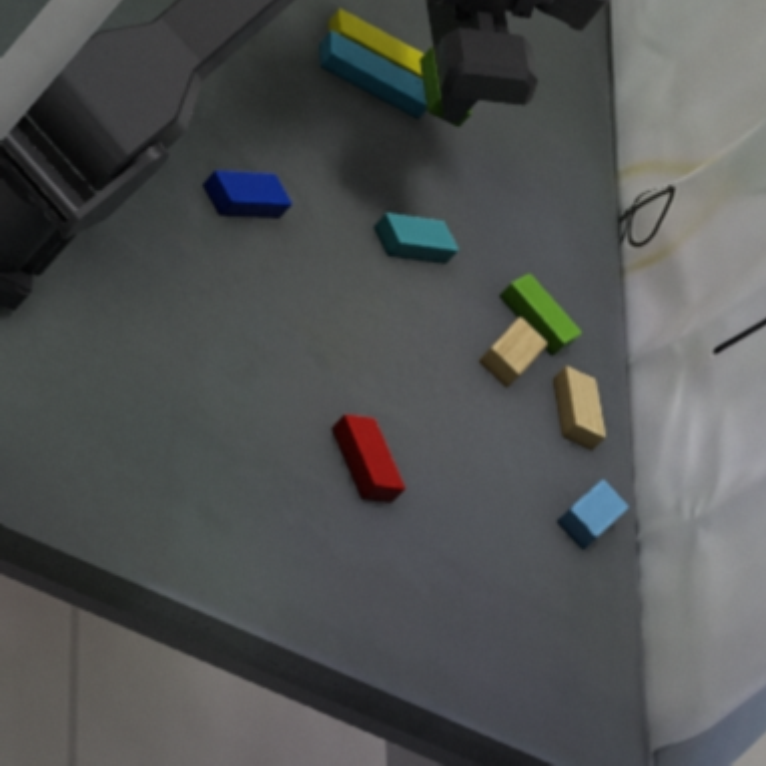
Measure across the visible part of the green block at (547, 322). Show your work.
Physical span ≈ 5.8 cm
Edges: (512, 282), (569, 346)
Apparent span = sqrt((569 - 512)^2 + (346 - 282)^2) = 86 px
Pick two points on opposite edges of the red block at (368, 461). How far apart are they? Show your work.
Physical span ≈ 6.0 cm
Edges: (349, 415), (387, 503)
Apparent span = sqrt((387 - 349)^2 + (503 - 415)^2) = 96 px
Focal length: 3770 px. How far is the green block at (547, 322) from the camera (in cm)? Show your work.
Distance from the camera = focal length * physical span / apparent span = 3770 * 5.8 / 86 = 254.3 cm
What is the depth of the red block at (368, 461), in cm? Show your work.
Distance from the camera = focal length * physical span / apparent span = 3770 * 6.0 / 96 = 235.6 cm
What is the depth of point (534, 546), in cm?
239.5
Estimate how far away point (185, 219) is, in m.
2.37
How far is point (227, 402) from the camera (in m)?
2.28
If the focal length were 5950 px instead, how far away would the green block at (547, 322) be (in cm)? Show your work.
Distance from the camera = focal length * physical span / apparent span = 5950 * 5.8 / 86 = 401.3 cm
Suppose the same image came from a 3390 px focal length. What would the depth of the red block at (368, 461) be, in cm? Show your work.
Distance from the camera = focal length * physical span / apparent span = 3390 * 6.0 / 96 = 211.9 cm
